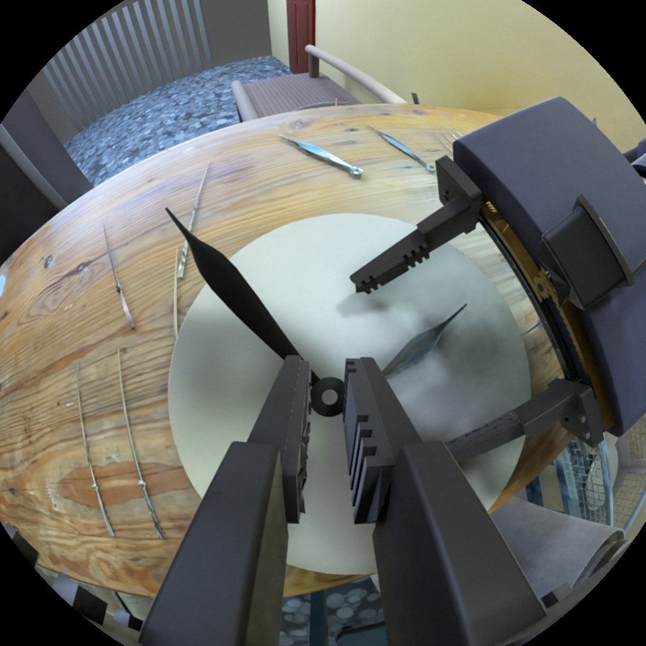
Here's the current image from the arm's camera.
(1) What depth does the camera see the light blue mesh basket seen at <570, 465> at (millimeters)?
Solution: Roughly 345 millimeters from the viewpoint.
(2) Find the depth of the point at <494, 487>. Give it in millimeters.
Solution: Somewhere near 100 millimeters.
(3) How far is the point at <451, 405> from me, looking through this camera (millimeters)?
Solution: The depth is 115 millimeters.
(4) Need to know if the point at <246, 416> is further from the camera than the point at <353, 381>. Write 1 for yes and 0 for no.
Solution: 1
(5) What's the camera depth reading for the point at <327, 372> (millimeters)?
Solution: Roughly 120 millimeters.
